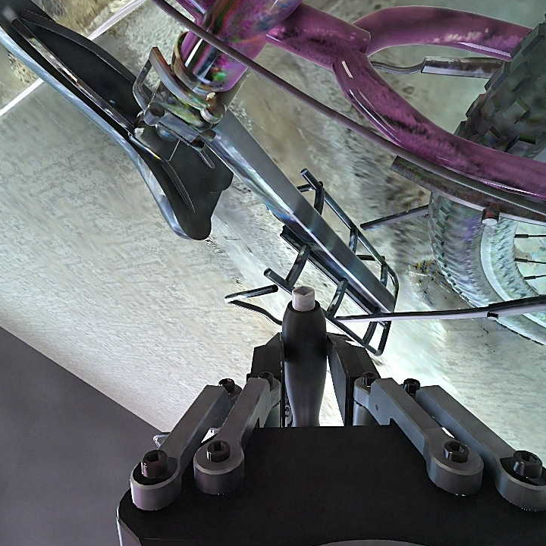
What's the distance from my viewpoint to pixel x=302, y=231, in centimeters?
41.3 cm

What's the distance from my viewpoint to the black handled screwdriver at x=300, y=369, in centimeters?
17.8 cm

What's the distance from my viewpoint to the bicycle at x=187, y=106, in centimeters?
28.5 cm

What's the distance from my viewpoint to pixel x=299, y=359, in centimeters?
17.6 cm

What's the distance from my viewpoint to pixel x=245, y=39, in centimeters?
21.9 cm

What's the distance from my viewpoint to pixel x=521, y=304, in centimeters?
29.7 cm

